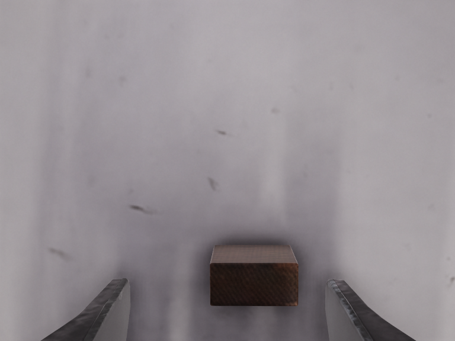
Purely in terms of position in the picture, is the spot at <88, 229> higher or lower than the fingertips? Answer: higher
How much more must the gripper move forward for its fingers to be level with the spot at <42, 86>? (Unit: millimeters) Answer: 29 millimeters
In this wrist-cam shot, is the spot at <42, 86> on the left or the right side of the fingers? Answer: left
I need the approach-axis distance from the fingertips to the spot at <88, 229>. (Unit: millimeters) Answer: 22 millimeters
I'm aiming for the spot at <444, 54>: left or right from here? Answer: right
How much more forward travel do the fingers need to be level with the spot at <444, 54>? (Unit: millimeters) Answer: 25 millimeters
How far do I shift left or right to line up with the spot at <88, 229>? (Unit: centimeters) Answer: 6 centimeters to the left
